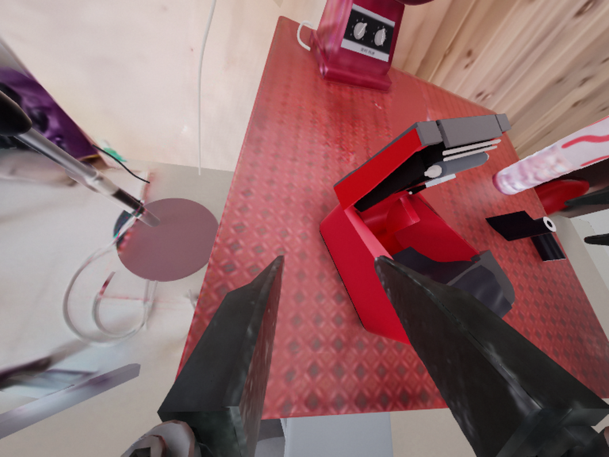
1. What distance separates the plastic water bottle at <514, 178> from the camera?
0.376 meters
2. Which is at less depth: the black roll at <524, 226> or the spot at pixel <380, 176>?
The spot at pixel <380, 176>
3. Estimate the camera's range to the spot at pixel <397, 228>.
0.237 meters
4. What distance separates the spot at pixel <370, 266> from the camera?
0.170 meters
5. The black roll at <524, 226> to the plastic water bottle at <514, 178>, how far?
0.127 meters
